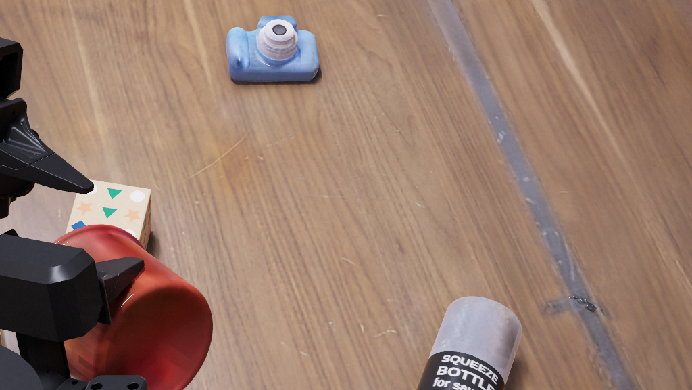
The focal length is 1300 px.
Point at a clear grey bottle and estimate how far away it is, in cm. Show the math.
Location: (465, 338)
Edges: (435, 338), (512, 363)
Apparent size = √((512 − 435)² + (363 − 338)²) = 81 px
Physical size ≈ 6.1 cm
Distance from the camera = focal length × physical size / apparent size = 1300 × 6.1 / 81 = 97.9 cm
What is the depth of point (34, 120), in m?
1.13
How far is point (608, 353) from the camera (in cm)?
106.5
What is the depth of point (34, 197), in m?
1.08
